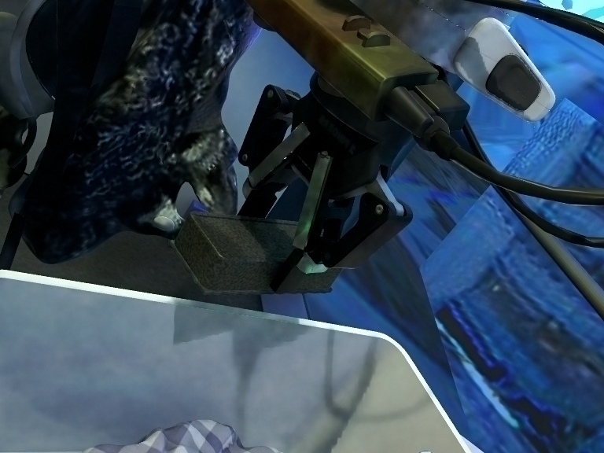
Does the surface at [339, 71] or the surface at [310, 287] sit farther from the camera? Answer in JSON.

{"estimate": "surface at [310, 287]"}

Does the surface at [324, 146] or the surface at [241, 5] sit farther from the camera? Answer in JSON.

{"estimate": "surface at [241, 5]"}

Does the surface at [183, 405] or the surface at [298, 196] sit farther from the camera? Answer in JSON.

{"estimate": "surface at [298, 196]"}

